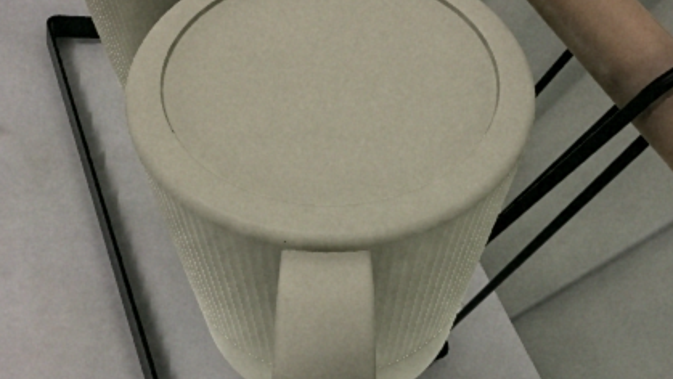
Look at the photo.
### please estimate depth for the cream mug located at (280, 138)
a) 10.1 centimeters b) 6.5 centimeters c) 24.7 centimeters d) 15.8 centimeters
a)

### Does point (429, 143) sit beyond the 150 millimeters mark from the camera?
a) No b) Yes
a)

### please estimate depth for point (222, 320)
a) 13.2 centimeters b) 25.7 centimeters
a)

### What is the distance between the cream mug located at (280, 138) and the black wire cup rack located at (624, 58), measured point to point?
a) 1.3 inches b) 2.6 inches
b)

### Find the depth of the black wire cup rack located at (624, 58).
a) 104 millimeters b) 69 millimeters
a)

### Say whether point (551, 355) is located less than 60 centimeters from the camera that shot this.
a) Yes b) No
a)

